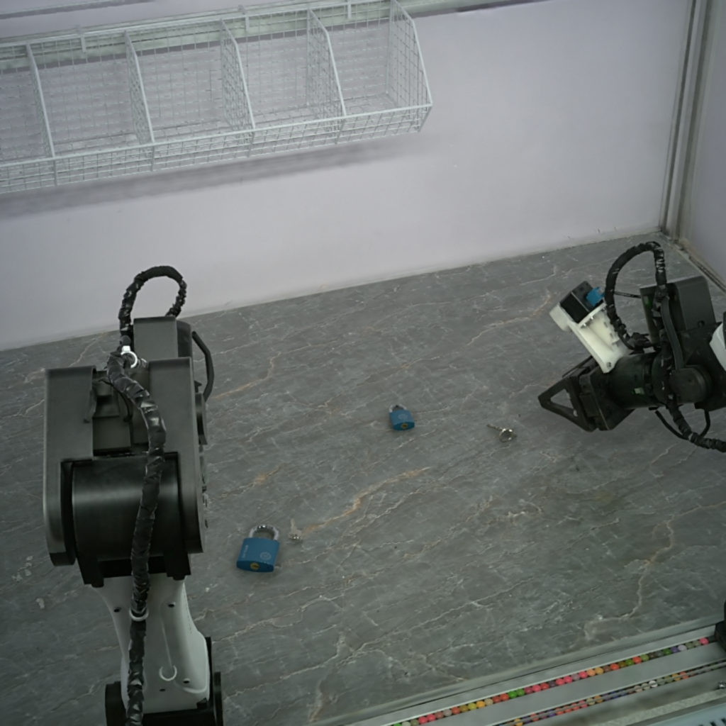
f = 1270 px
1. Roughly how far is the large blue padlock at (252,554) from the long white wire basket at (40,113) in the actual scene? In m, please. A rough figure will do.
Around 0.6 metres, point to point.
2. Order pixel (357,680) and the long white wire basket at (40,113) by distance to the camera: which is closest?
Pixel (357,680) is in front.
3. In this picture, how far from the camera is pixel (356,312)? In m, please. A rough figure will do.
I'd estimate 1.7 metres.
